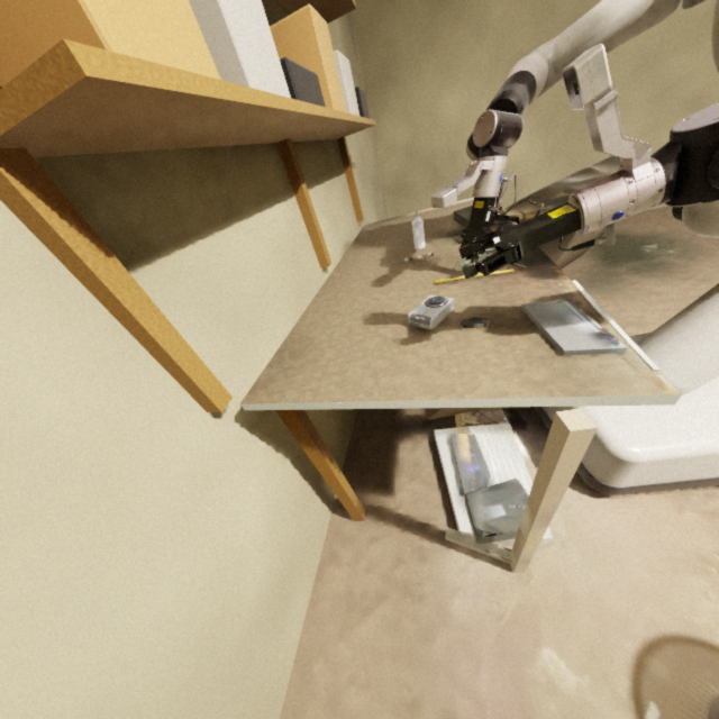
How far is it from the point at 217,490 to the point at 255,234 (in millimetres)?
657

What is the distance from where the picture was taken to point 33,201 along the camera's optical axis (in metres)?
0.30

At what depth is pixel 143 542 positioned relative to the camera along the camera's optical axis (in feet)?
1.35

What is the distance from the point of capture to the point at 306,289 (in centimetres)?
97.2

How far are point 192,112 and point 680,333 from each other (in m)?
1.20

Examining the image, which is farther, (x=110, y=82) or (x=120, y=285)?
(x=120, y=285)

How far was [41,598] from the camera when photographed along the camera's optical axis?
12.07 inches

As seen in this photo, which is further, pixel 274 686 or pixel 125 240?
pixel 274 686

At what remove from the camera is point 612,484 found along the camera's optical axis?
777mm

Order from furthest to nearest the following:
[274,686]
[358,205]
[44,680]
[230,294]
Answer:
1. [358,205]
2. [274,686]
3. [230,294]
4. [44,680]

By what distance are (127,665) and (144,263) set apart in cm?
62.4

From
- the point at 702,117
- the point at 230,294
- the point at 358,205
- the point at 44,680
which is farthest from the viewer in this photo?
the point at 358,205

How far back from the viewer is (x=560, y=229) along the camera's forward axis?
34.4cm

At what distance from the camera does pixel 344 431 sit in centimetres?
122.2

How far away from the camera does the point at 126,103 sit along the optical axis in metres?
0.27

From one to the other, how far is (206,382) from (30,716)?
424 mm

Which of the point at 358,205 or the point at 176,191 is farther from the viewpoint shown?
the point at 358,205

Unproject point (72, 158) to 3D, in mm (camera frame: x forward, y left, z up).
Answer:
(363, 407, 284)

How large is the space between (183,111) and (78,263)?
0.25 m

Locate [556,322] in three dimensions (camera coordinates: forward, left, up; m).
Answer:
(0.452, -0.348, 0.065)

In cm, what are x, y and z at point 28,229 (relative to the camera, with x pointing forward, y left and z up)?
(31.9, 41.2, 16.2)

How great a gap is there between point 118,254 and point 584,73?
0.64m

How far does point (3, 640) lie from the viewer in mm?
280
